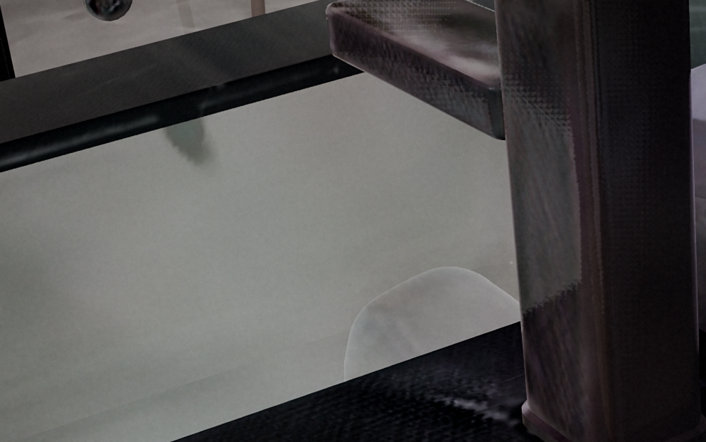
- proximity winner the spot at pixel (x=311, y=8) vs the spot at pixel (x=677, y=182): spot at pixel (x=677, y=182)
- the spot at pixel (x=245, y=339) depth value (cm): 85.9
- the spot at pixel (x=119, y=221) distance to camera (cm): 82.0
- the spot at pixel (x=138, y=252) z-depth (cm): 82.8
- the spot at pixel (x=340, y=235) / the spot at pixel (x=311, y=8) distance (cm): 13.6
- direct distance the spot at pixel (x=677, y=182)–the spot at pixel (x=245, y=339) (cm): 43.7
